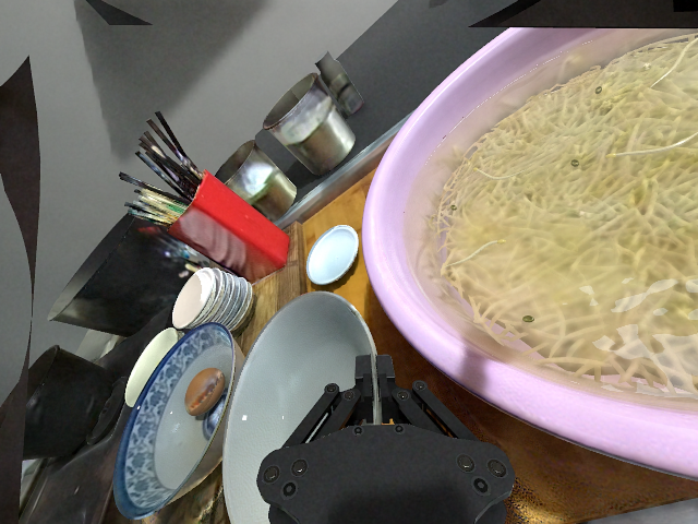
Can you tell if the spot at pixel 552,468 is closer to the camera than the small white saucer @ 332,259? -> Yes
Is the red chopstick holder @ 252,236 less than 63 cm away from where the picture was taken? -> Yes
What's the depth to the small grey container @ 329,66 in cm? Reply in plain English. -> Around 55.7 cm.
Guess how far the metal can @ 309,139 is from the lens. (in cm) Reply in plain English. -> The metal can @ 309,139 sits about 49.3 cm away.
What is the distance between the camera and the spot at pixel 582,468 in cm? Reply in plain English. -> Estimated at 18.2 cm.
